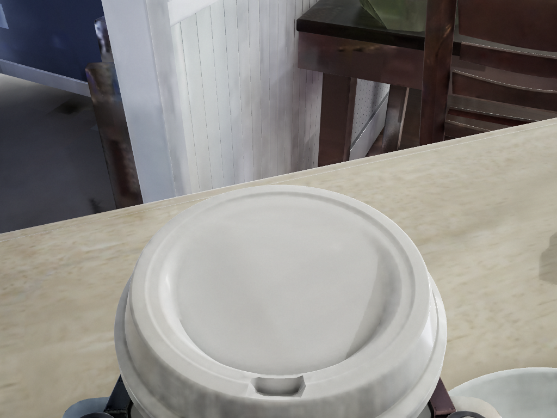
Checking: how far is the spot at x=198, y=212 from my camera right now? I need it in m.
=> Roughly 0.162 meters.
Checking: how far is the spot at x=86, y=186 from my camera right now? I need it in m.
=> Roughly 1.930 meters.
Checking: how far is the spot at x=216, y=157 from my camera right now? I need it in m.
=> Roughly 0.966 meters.
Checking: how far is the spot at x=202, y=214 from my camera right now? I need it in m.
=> Roughly 0.163 meters.
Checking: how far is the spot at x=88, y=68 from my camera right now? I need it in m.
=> Roughly 0.789 meters.
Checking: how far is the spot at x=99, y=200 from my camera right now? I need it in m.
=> Roughly 1.867 meters.
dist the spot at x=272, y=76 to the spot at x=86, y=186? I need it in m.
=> They're about 1.094 meters apart.
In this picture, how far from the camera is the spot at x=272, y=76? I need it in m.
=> 1.091 meters, roughly.
